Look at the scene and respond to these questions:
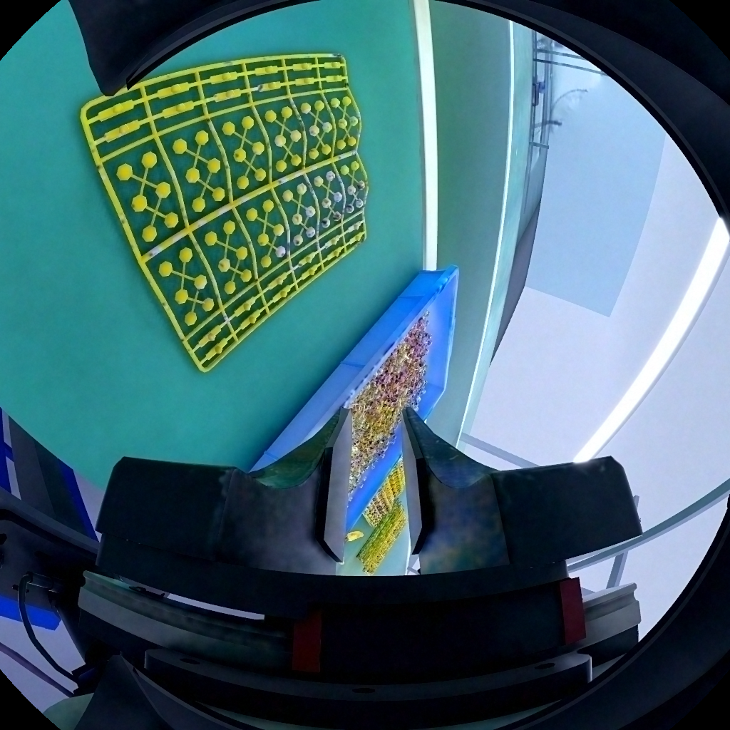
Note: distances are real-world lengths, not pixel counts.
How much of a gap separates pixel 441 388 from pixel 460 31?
70.8cm

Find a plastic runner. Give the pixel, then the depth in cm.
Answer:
(389, 496), 80.8 cm

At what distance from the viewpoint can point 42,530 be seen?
11.7cm

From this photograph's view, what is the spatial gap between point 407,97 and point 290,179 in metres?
0.220

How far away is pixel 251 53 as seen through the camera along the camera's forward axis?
0.461 feet

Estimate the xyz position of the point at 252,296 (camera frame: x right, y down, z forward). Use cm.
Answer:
(-8.7, -5.3, 24.0)

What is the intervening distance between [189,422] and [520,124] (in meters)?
1.221

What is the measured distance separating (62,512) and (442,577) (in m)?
0.329

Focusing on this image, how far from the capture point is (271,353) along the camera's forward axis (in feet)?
0.948

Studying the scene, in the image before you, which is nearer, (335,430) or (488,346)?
(335,430)

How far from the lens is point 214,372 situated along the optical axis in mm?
239

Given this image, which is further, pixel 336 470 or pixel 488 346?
pixel 488 346

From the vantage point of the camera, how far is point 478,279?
87.4cm

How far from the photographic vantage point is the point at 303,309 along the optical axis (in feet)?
0.999

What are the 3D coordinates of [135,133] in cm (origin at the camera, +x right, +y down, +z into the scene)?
(-12.6, -12.7, 11.6)

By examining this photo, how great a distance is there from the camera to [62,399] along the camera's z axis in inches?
5.29

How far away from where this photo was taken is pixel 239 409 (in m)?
0.277

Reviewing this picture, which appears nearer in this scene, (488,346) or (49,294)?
(49,294)
